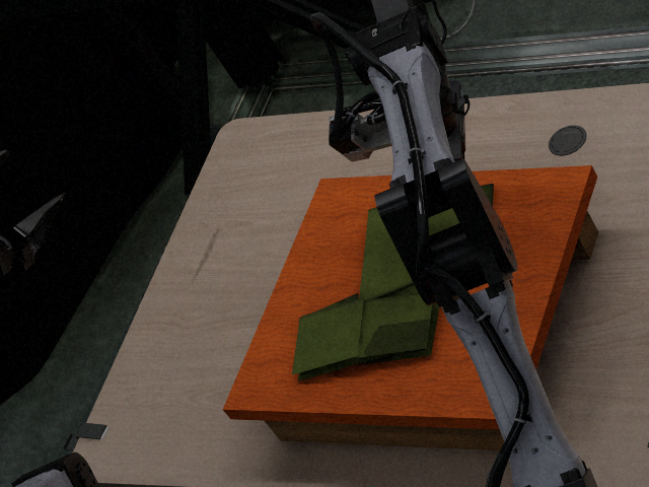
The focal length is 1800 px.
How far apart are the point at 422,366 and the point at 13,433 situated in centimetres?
155.4

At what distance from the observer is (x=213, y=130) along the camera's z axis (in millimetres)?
3635

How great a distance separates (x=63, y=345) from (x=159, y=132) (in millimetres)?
481

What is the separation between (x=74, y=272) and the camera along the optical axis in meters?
3.46

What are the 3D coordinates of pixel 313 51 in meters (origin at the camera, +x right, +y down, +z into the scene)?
(-0.022, -0.389, 3.655)

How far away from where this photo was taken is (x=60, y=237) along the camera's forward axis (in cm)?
344.0

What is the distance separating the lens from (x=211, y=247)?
2365 millimetres

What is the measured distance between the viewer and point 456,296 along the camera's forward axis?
1711mm

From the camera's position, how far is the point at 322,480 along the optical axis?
79.43 inches

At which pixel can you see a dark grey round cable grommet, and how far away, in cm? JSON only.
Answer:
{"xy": [569, 134], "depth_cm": 219.5}

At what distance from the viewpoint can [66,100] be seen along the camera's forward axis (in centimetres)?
340.1

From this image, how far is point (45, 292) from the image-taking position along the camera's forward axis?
340.8 centimetres

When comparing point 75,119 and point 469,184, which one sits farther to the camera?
point 75,119

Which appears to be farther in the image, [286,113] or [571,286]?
[286,113]

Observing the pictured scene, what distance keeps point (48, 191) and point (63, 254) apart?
12.7 cm

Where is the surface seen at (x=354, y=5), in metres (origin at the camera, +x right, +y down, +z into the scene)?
(0.059, -0.472, 3.584)

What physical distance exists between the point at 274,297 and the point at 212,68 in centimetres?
173.3
